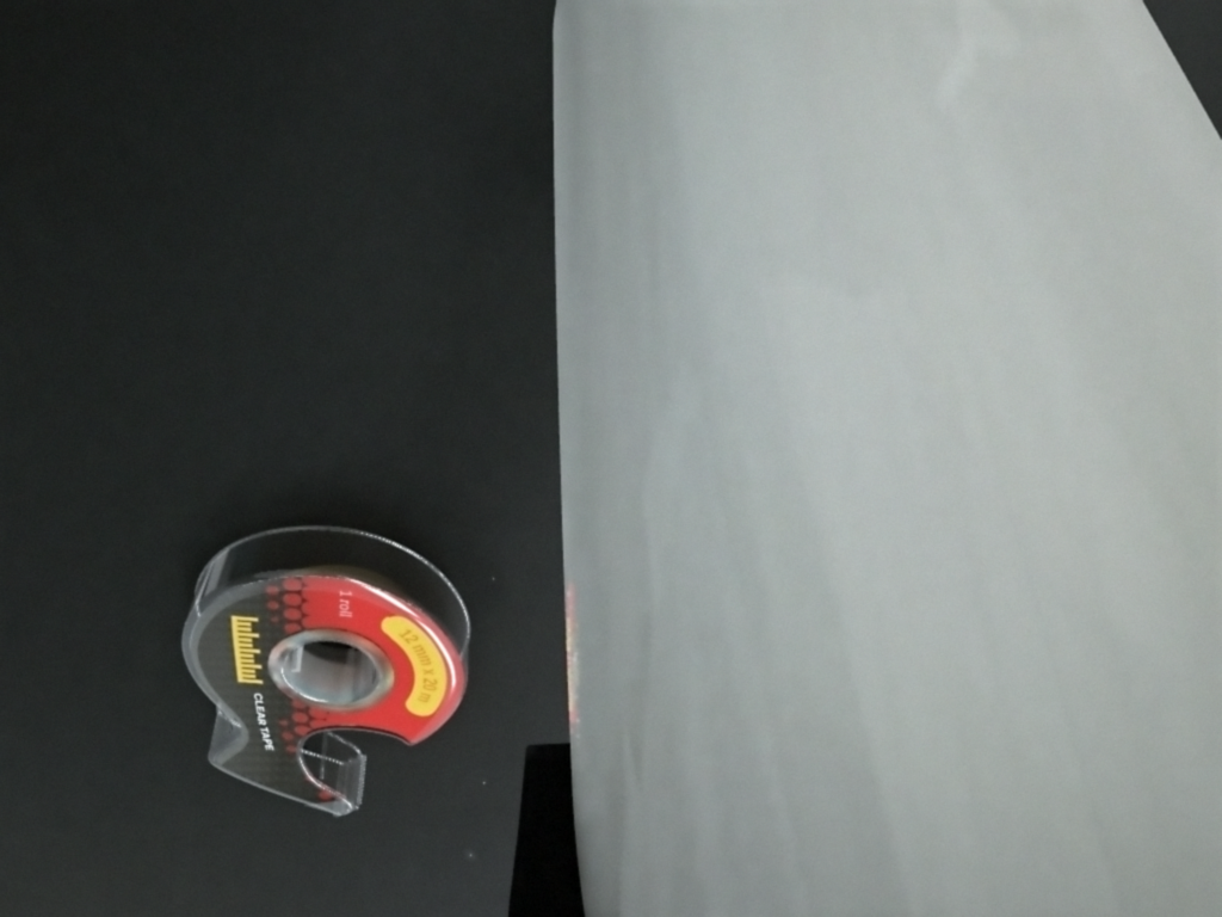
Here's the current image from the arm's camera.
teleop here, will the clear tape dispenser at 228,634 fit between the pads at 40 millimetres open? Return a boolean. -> False
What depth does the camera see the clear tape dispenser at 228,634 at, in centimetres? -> 26.3 centimetres.
